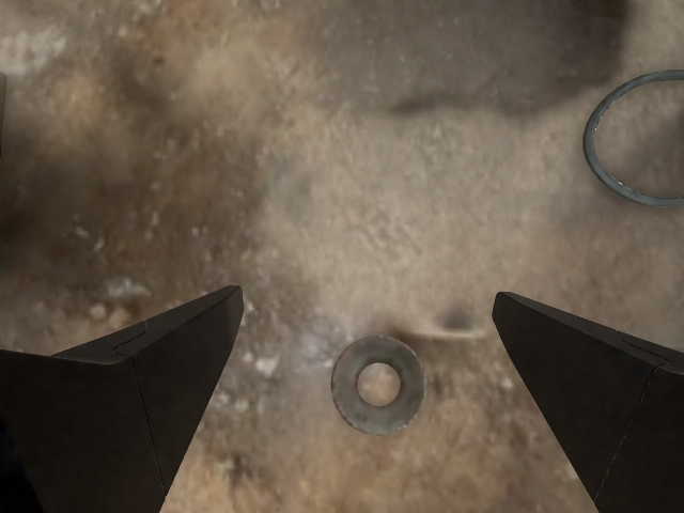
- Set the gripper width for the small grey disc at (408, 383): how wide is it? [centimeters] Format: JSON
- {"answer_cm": 5.6}
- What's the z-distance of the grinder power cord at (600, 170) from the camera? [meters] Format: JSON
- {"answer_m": 0.196}
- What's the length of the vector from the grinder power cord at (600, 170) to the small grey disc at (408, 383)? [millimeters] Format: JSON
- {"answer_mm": 172}
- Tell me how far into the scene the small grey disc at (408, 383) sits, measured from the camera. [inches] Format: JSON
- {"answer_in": 7.4}
